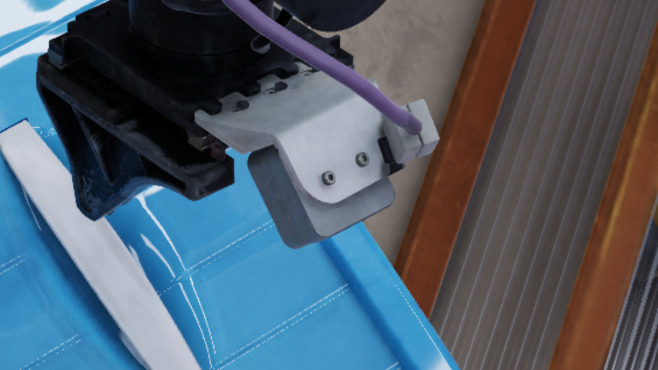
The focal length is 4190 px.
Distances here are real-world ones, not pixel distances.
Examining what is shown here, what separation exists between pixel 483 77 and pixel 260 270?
33.6 cm

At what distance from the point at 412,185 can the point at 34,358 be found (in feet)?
1.276

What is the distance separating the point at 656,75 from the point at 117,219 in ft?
1.052

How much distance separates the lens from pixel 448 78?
213.0 centimetres

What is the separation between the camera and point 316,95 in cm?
160.9

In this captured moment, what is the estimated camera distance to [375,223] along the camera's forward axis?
6.807ft

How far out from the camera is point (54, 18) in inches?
71.87

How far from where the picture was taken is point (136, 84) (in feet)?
5.362

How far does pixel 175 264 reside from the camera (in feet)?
5.900

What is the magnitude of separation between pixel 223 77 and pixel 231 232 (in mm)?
194

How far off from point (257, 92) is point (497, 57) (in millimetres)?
515

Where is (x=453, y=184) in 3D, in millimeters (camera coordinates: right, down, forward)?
(62, 0, 2081)

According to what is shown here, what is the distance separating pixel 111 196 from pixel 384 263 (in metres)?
0.174

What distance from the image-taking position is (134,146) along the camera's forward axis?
1.637 metres

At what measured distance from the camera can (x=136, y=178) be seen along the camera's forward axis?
1.658 m

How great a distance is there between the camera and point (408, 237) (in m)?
2.055

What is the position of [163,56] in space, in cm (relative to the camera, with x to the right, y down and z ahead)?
(-6.4, -5.0, 163.0)

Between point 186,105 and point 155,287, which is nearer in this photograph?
point 186,105

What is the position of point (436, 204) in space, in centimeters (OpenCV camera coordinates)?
(5.3, 0.9, 207.1)
